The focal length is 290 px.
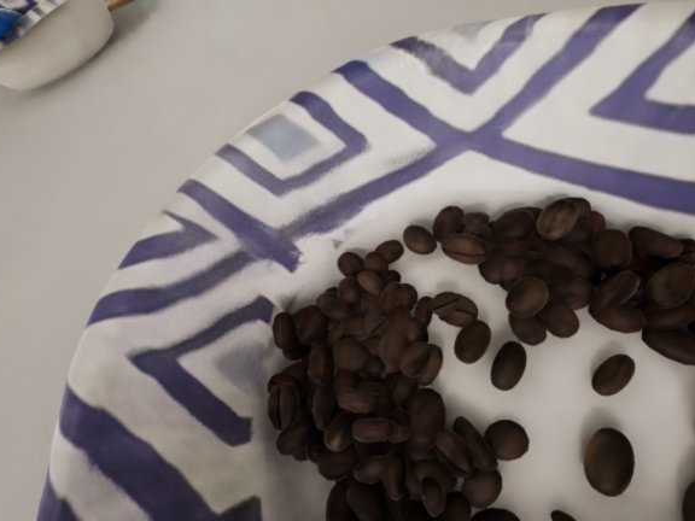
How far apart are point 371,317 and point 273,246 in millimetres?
30

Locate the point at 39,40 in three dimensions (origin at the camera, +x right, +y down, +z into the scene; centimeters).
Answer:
(-21.5, -15.5, 22.3)

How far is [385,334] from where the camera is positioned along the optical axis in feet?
0.22

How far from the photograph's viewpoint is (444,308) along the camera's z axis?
0.220 feet

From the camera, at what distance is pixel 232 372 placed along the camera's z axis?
0.07m

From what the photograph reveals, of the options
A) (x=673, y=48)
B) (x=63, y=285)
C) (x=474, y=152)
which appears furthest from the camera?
(x=63, y=285)

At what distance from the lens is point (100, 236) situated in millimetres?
134

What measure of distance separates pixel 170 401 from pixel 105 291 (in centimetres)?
2.5

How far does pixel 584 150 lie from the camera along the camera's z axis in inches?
2.44

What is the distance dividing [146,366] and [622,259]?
0.10m

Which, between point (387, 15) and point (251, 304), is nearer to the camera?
point (251, 304)

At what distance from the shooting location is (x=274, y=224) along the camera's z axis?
0.245ft

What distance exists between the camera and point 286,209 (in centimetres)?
7.5

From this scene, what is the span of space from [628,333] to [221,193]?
93 mm

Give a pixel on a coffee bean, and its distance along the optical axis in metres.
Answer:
(392,472), 0.052 metres

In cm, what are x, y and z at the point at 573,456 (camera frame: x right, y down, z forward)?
(4.2, 3.7, 5.1)

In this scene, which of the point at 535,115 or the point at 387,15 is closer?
the point at 535,115

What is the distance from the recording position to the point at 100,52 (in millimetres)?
257
